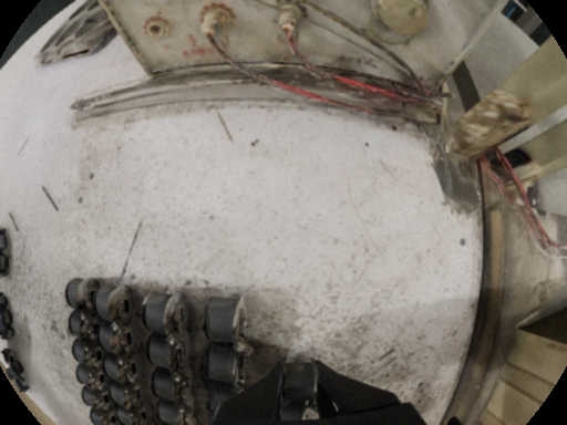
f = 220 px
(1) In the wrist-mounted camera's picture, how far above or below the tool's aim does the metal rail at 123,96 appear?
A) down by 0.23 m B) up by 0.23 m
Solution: B
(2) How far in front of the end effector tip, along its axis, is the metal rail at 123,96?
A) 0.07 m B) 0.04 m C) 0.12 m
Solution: B
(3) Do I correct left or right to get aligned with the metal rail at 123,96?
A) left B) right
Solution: A
